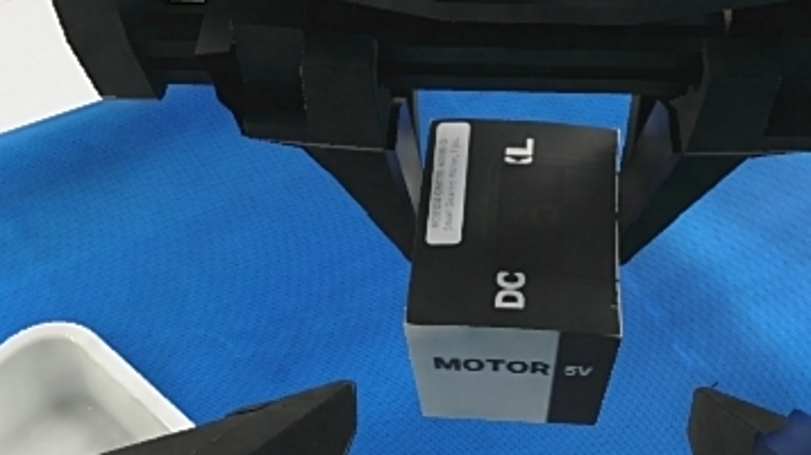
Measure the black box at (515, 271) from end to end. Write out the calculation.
True span ≈ 7.7 cm
Edges: (508, 420), (524, 121)
Span in the image = √((524 − 508)² + (420 − 121)²) = 299 px
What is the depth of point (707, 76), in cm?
13.1
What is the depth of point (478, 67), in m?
0.142
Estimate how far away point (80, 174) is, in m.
0.524
